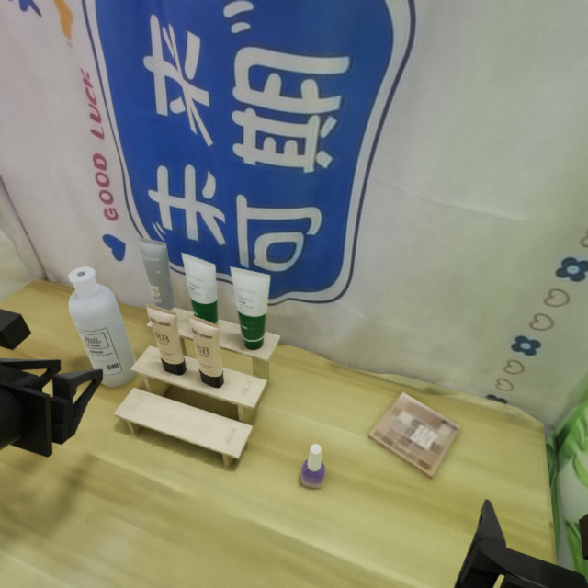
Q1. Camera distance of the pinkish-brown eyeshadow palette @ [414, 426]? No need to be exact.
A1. 0.64 m

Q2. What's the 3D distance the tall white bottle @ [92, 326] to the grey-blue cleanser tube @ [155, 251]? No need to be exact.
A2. 0.15 m

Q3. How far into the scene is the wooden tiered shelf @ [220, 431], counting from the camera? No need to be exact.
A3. 0.59 m

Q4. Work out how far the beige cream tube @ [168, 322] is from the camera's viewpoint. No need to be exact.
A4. 0.54 m

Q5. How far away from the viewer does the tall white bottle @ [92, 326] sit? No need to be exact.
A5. 0.60 m

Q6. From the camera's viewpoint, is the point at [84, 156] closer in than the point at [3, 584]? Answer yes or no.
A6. No

